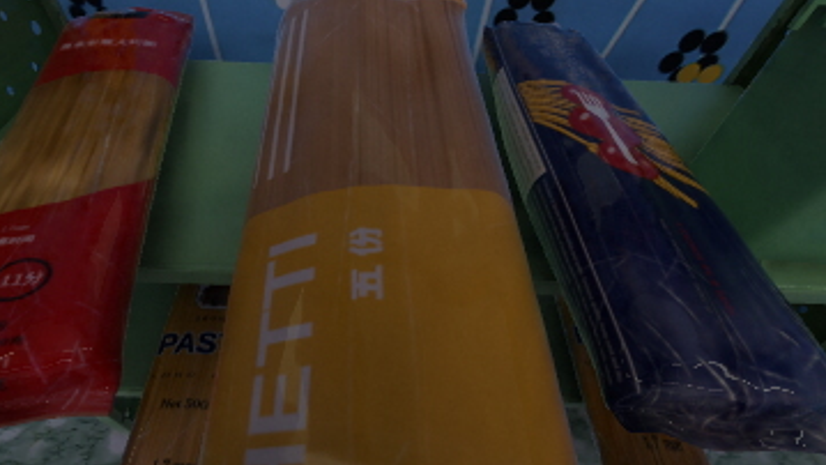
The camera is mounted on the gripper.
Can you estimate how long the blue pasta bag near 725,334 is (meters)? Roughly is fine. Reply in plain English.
close to 0.23 metres
